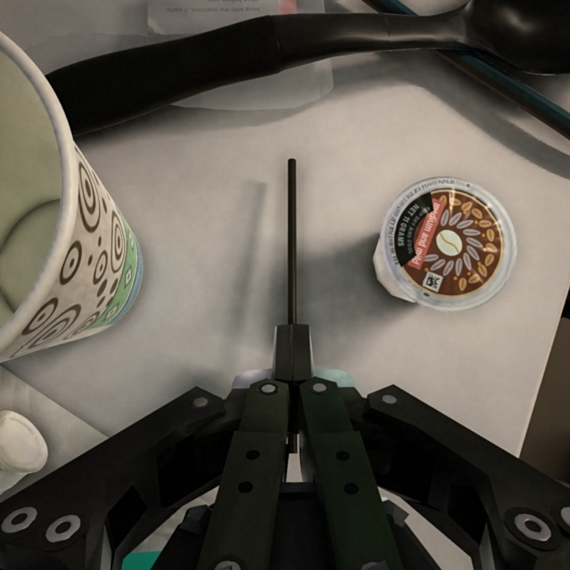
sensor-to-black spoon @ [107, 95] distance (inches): 7.7
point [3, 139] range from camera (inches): 6.1
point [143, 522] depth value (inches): 4.6
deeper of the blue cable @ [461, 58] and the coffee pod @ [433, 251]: blue cable
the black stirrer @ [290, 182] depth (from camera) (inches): 7.9
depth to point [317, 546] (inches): 3.6
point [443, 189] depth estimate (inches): 6.8
